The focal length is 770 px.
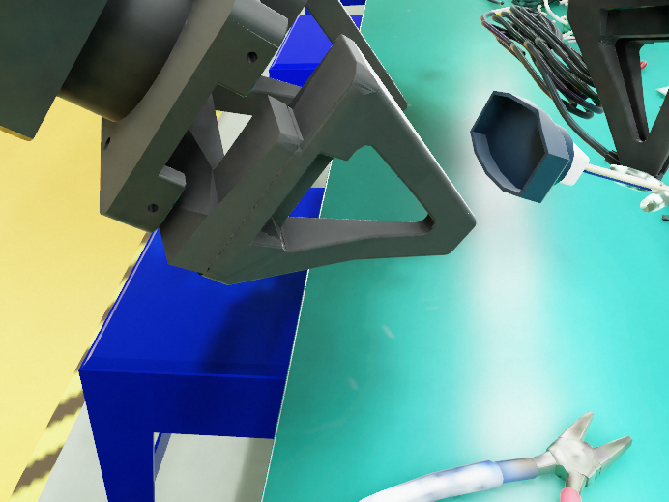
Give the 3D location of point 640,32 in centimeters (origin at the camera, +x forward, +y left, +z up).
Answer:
(32.5, -12.8, 9.2)

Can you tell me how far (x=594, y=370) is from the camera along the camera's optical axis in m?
0.408

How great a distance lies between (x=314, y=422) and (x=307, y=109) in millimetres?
238

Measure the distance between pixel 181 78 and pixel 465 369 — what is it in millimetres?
283

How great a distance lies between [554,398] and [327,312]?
137 millimetres

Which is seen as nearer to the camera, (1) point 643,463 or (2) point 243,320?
(1) point 643,463

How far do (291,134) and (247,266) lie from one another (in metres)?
0.039

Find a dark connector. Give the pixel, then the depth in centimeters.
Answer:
[515, 139], 30.2 centimeters

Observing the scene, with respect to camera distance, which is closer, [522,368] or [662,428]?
[662,428]

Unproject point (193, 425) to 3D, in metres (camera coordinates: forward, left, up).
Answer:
(0.884, 0.162, -0.200)

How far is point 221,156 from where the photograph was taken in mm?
208

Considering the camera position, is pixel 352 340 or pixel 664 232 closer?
pixel 352 340

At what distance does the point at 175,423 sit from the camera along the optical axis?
885 mm

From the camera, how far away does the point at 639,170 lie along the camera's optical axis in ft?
1.116

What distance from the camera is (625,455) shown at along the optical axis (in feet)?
1.191

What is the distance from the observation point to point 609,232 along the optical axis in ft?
1.674

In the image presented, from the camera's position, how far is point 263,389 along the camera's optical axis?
0.842 metres

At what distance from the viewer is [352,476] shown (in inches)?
14.14
